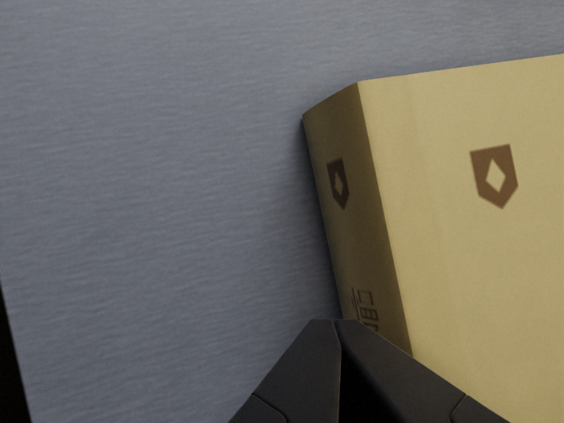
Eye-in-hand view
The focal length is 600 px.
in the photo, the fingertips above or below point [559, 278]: Below
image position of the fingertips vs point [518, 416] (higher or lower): Higher
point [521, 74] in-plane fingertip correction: Right by 42 millimeters and up by 46 millimeters
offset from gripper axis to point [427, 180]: Right by 20 millimeters and up by 27 millimeters
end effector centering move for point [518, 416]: Right by 39 millimeters and down by 19 millimeters
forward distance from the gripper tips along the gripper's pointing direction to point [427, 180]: 17 millimeters
